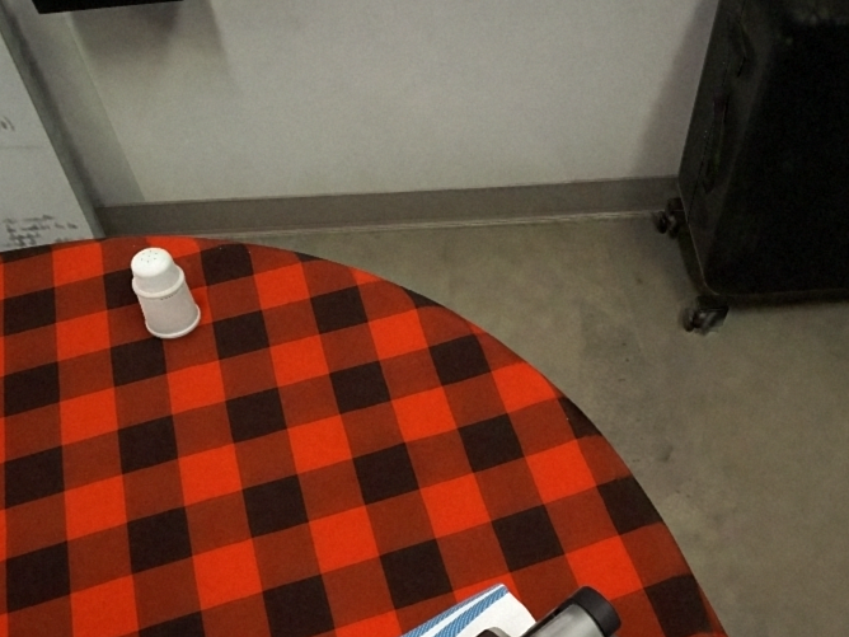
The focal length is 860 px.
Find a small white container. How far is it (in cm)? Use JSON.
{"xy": [173, 308], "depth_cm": 67.1}
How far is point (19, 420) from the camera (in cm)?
65.0
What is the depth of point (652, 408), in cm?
154.4
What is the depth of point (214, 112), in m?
1.523
